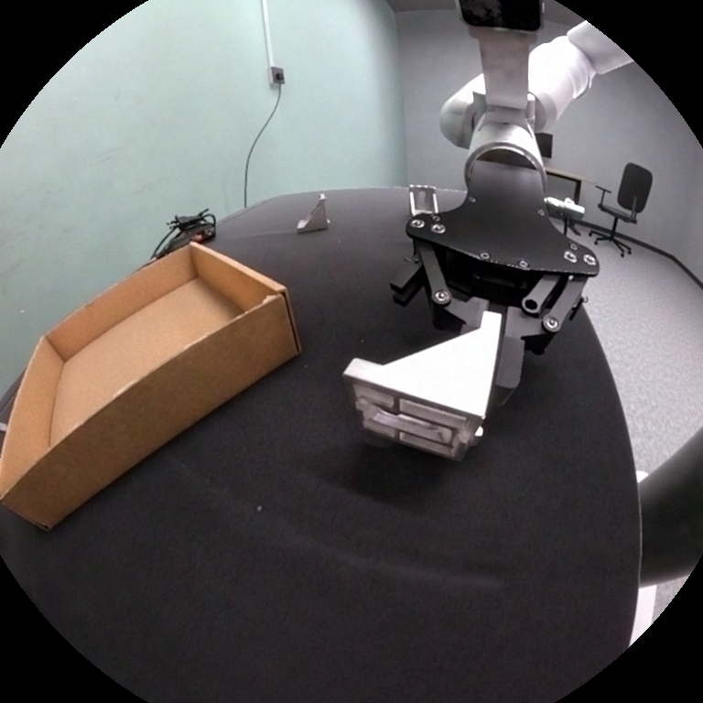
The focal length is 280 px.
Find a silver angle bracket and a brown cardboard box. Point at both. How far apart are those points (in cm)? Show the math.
Silver angle bracket: at (409, 387), depth ≈ 7.1 cm
Brown cardboard box: at (134, 337), depth ≈ 19.5 cm
Difference in the image plane ≈ 20.8 cm
Depth difference = 19.5 − 7.1 = 12.4 cm
Straight-line distance = √(difference in the image plane² + depth difference²) = √(20.8² + 12.4²) = 24.2 cm
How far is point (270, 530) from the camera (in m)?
0.086
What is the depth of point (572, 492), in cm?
7.8
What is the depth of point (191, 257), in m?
0.253
